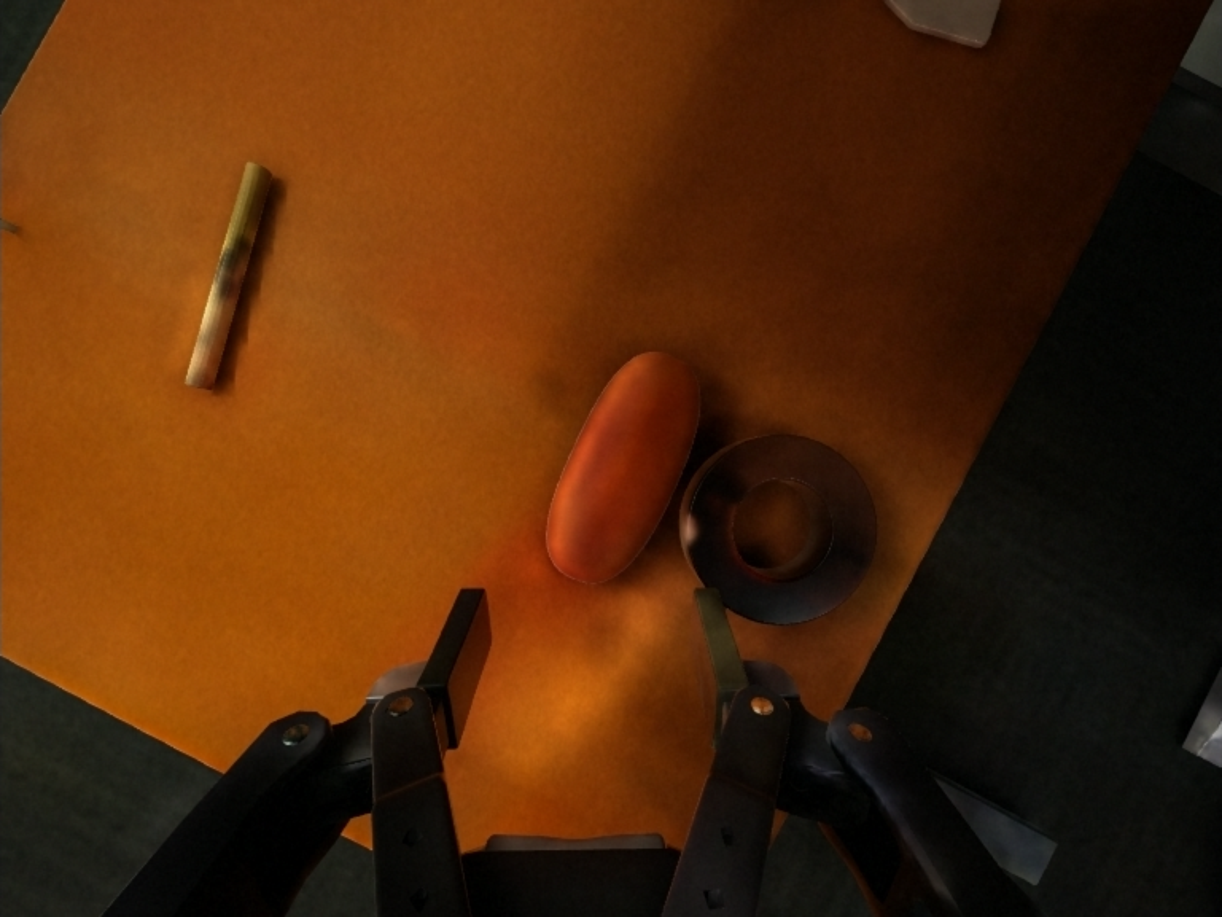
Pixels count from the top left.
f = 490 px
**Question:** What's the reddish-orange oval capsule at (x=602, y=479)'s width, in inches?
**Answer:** 1.5 inches

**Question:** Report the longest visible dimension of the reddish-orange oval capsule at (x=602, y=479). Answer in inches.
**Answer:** 3.3 inches

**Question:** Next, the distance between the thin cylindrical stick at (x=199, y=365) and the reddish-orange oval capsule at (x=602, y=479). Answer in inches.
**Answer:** 6.0 inches

